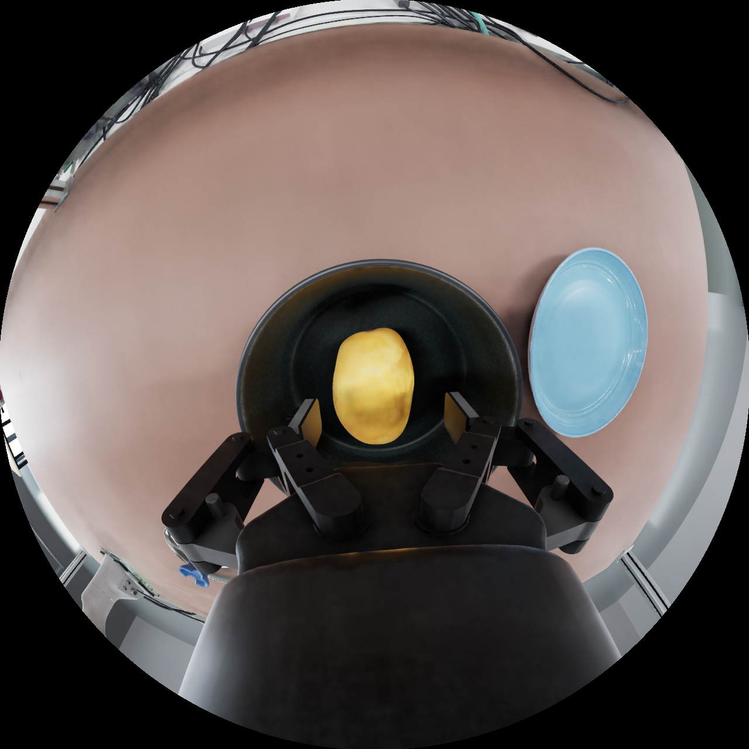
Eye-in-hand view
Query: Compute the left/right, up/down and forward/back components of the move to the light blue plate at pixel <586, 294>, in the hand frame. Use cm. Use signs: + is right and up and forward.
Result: +21.3, +8.7, +7.0
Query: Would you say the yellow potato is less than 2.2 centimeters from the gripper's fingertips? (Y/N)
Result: N.
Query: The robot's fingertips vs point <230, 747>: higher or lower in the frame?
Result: Higher.
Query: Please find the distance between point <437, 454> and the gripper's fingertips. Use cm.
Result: 9.0
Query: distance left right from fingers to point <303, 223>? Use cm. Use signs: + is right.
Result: -6.3
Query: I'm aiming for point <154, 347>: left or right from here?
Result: left
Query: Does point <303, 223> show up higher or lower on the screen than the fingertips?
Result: Higher.
